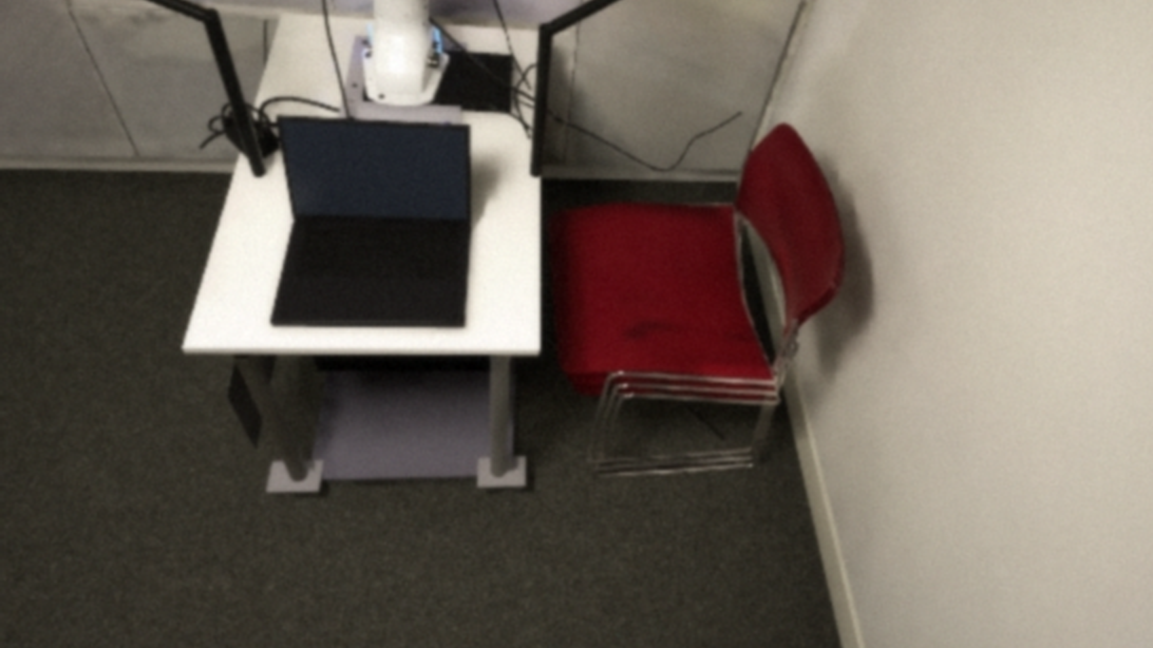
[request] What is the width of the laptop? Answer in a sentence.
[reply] I'd put it at 0.33 m.
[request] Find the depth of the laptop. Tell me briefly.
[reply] About 1.58 m from the camera.
